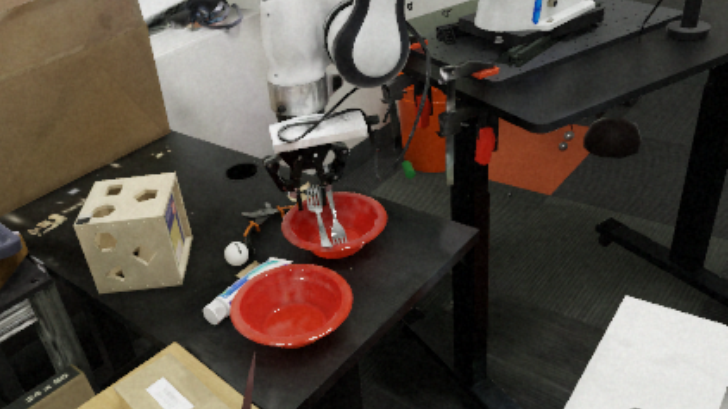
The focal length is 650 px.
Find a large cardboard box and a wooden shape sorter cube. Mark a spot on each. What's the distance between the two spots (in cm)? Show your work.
Large cardboard box: at (76, 81), depth ≈ 137.7 cm
Wooden shape sorter cube: at (161, 216), depth ≈ 101.4 cm
Offset in the image plane ≈ 38.1 cm
Depth offset = 137.7 - 101.4 = 36.3 cm
Straight-line distance = sqrt(offset in the image plane^2 + depth offset^2) = sqrt(38.1^2 + 36.3^2) = 52.6 cm
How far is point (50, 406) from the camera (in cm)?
104.4
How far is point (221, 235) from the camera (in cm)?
119.7
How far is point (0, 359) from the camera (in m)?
1.88
